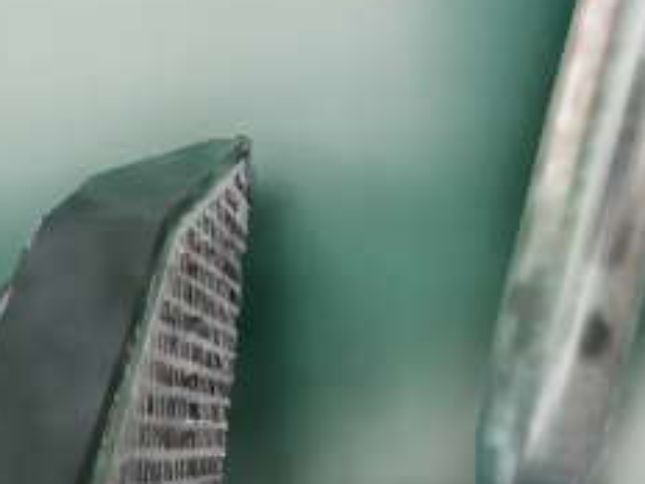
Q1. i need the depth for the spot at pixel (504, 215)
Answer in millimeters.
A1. Its depth is about 110 mm.

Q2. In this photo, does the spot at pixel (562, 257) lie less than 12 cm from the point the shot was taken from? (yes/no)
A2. Yes

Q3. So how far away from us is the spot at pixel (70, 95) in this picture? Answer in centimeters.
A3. About 11.3 cm from the camera.

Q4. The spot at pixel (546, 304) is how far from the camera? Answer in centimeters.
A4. Looks like 9.8 cm.

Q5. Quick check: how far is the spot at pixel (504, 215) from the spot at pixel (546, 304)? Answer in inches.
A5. approx 0.5 in

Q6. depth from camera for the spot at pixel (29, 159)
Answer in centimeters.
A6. 11.3 cm, roughly.

